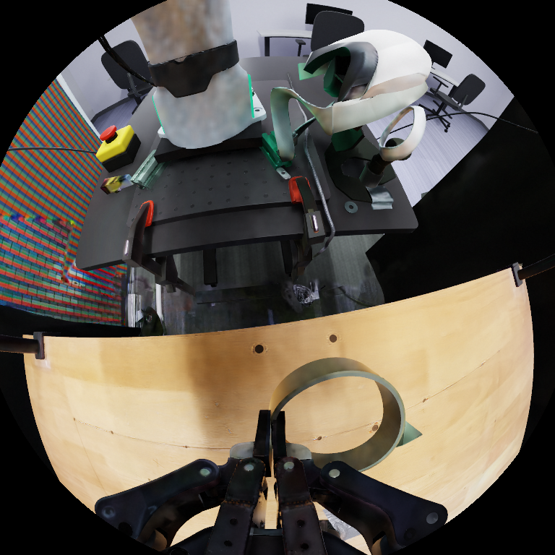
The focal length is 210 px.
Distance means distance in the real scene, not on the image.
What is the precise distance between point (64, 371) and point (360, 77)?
540 mm

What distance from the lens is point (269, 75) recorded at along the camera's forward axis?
0.417m

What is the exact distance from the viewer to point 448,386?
0.190m

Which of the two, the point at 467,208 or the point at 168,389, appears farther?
the point at 467,208

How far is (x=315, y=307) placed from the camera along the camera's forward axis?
1079mm

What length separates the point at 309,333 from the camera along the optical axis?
0.212m

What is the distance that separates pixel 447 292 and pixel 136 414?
0.456 meters

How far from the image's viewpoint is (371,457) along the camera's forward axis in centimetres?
8.8

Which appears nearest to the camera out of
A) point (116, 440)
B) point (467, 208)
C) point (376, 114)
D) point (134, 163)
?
point (376, 114)

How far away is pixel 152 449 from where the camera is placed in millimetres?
164

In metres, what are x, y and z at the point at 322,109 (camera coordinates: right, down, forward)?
(0.042, -0.155, 0.142)

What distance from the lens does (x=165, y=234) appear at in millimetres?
261

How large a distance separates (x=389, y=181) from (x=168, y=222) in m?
0.366

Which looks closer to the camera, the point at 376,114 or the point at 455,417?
the point at 376,114

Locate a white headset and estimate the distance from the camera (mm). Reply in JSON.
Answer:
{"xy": [388, 87], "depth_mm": 106}

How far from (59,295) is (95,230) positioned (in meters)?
0.584

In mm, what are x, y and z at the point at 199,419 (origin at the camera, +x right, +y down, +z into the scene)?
(-88, 161, 183)

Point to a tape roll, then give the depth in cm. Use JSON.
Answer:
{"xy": [399, 433], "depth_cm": 8.1}

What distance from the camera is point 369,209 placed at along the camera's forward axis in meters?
0.277
